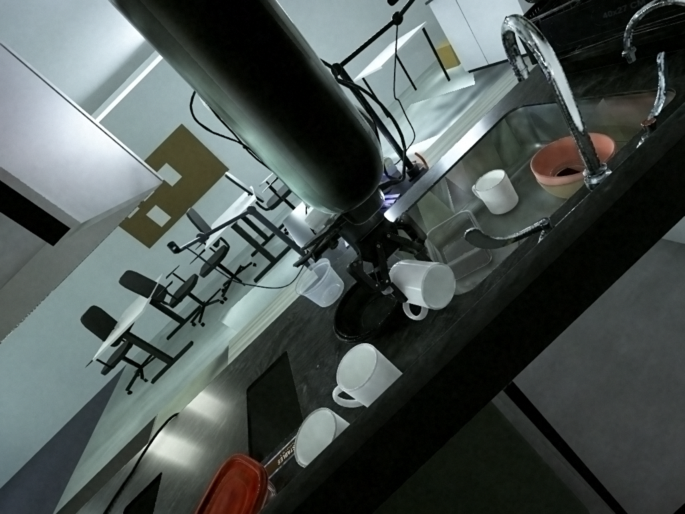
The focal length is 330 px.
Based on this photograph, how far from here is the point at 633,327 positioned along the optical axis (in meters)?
1.049

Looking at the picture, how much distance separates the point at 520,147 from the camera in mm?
954

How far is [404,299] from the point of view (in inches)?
20.33

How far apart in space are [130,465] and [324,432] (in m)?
0.859

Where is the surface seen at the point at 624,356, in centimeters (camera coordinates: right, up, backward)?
(85.8, -30.2, -101.5)

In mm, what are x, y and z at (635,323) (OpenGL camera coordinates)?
(926, -210, -1052)

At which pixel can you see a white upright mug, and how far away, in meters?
[354, 373], 0.540 meters

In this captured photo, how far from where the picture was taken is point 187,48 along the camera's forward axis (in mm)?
236

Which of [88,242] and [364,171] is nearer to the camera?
[364,171]

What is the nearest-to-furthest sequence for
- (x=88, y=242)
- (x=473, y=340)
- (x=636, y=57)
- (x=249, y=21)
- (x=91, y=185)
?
(x=249, y=21) < (x=91, y=185) < (x=473, y=340) < (x=88, y=242) < (x=636, y=57)

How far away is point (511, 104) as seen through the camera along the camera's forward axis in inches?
36.46

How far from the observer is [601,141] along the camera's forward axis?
0.710 metres

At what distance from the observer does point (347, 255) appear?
97.1cm

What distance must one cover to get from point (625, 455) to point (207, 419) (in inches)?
43.27

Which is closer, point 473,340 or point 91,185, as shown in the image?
point 91,185

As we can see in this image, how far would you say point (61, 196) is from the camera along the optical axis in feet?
0.860

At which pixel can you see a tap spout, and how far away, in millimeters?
[546, 51], 395 millimeters

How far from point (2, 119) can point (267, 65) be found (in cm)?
23.8

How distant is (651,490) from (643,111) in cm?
87.2
